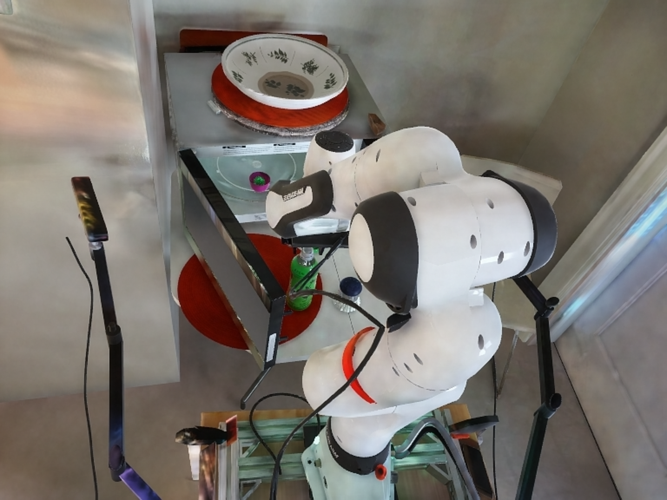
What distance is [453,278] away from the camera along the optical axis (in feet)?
1.609

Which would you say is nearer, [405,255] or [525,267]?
[405,255]

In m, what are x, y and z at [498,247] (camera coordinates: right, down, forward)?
(0.158, -0.002, 0.490)

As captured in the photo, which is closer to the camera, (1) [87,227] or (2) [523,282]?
(1) [87,227]

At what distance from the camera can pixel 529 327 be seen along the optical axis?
172.4 centimetres

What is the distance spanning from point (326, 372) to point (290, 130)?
0.747m

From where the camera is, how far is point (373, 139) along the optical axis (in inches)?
52.60

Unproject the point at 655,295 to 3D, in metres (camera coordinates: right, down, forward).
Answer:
(1.098, 0.156, 1.745)

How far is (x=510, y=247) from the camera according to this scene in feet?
1.624

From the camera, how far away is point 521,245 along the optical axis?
19.69 inches

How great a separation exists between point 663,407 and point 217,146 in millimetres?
1642

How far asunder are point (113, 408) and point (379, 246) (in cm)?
59.7

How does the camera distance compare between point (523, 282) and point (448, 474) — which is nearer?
point (448, 474)

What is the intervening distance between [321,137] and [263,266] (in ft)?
0.925

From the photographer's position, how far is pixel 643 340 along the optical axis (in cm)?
178.9

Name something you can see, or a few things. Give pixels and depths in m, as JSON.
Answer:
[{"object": "large white bowl", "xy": [284, 74], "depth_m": 1.428}, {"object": "mottled grey placemat", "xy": [333, 121], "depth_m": 1.346}]

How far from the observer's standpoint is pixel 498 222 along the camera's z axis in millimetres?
489

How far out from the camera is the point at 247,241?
40.88 inches
